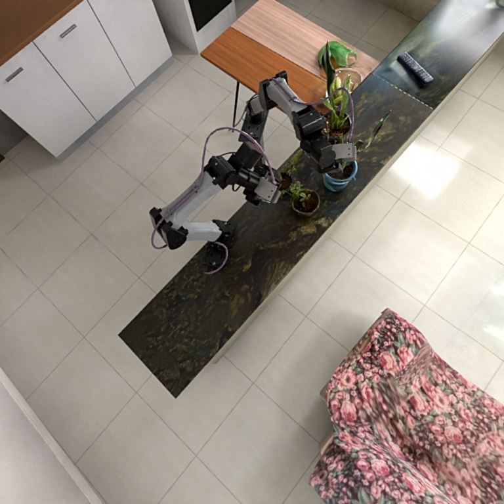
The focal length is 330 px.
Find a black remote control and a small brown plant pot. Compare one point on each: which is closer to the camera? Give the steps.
Black remote control: pixel (406, 58), depth ≈ 154.5 cm
Small brown plant pot: pixel (307, 202), depth ≈ 136.0 cm
Compare the depths: 136.0 < 154.5
Answer: small brown plant pot
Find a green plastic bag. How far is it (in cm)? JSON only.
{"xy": [338, 50], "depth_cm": 188.4}
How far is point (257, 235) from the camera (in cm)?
137.7
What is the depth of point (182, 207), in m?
0.926
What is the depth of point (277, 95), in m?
1.045
